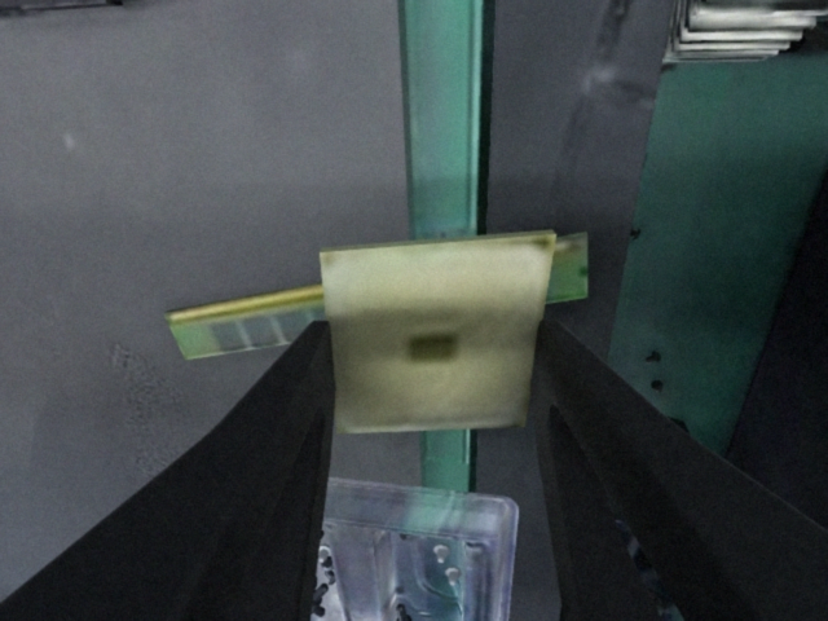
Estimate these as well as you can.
Along the line the hand is pointing, how far ahead of the fingertips does the green memory stick at pixel (274, 317) lie?
Answer:
The green memory stick at pixel (274, 317) is 4.3 centimetres ahead.
The green memory stick at pixel (274, 317) sideways from the fingers: how far?
Answer:
Best guess: 4.6 centimetres to the left.
